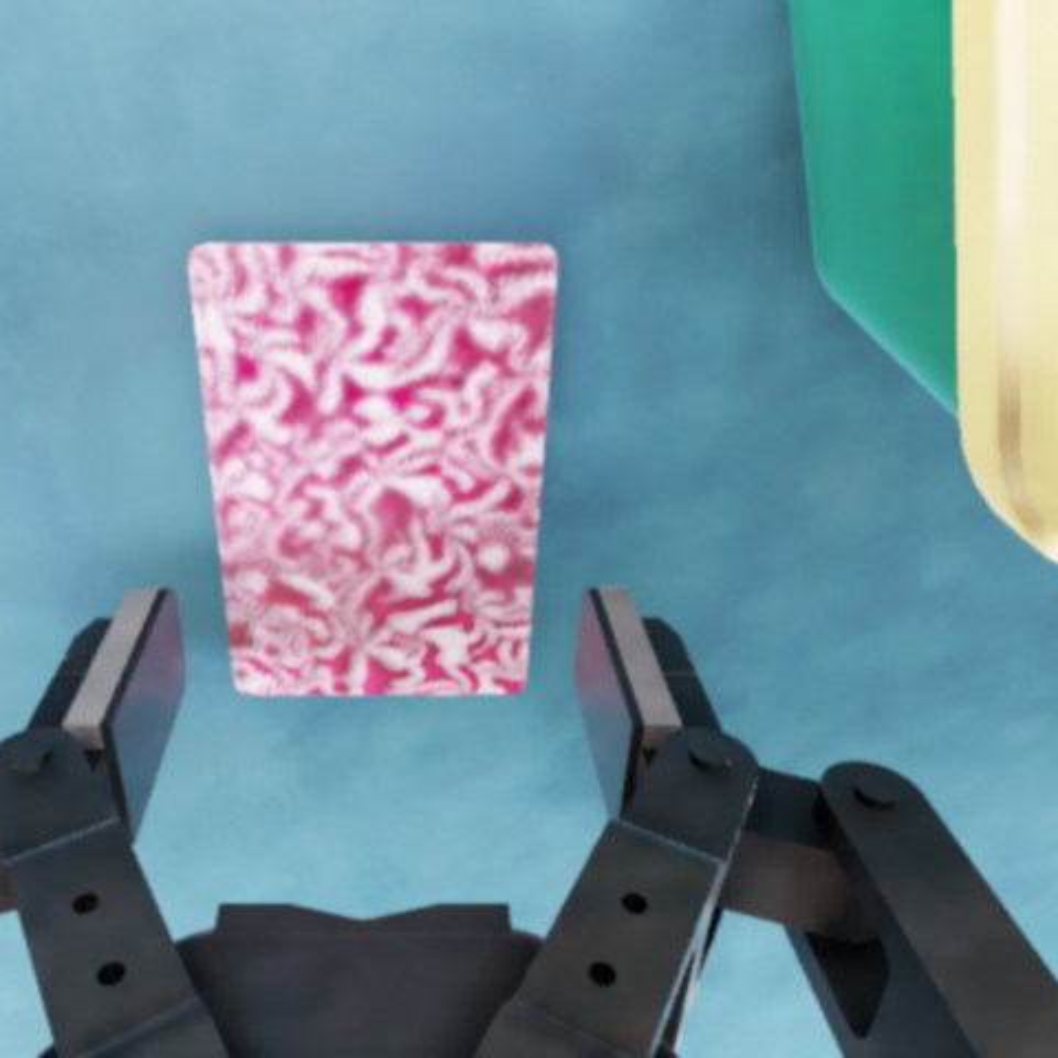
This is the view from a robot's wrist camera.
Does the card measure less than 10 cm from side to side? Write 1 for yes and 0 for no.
1
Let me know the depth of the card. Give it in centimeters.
15.3 cm
